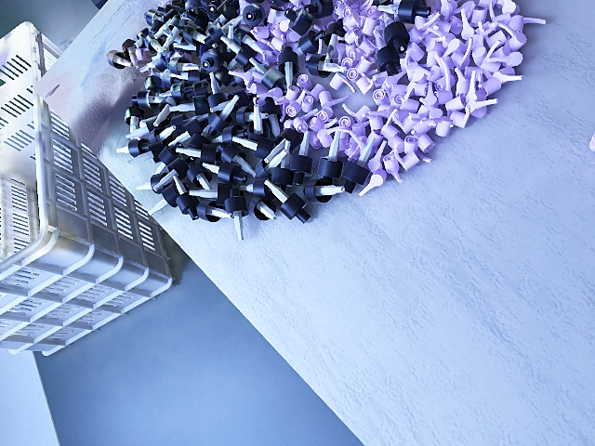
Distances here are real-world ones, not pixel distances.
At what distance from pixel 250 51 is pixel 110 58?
315 millimetres

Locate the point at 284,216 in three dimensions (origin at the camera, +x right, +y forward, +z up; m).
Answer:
(-0.016, 0.552, 0.009)

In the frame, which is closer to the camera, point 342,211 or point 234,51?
point 342,211

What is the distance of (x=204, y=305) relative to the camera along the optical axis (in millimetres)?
1038

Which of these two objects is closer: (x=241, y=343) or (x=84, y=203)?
(x=84, y=203)

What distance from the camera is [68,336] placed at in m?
1.122

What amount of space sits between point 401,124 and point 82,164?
73.8 cm

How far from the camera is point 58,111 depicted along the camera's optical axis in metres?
0.827

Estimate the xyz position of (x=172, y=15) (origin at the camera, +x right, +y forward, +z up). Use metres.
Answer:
(-0.211, 0.714, 0.351)

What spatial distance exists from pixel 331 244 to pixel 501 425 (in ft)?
0.820

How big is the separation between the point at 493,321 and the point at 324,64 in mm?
387

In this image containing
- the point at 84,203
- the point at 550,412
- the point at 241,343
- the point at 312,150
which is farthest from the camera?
the point at 241,343

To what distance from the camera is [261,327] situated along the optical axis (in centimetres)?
51.1

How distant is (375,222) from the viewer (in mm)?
502

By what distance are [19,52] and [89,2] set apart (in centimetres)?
82.4

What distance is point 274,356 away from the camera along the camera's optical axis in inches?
36.45

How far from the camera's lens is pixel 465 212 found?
0.466 metres

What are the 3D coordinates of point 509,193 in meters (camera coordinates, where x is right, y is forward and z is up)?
(0.229, 0.455, 0.032)

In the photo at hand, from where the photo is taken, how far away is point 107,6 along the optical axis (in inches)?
35.00

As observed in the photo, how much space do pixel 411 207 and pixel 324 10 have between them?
0.313 meters

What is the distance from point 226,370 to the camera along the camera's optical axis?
958 mm

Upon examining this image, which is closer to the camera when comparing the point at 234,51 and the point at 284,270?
the point at 284,270

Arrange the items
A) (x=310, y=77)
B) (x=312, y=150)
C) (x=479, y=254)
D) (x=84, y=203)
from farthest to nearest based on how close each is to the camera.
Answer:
(x=84, y=203) → (x=310, y=77) → (x=312, y=150) → (x=479, y=254)
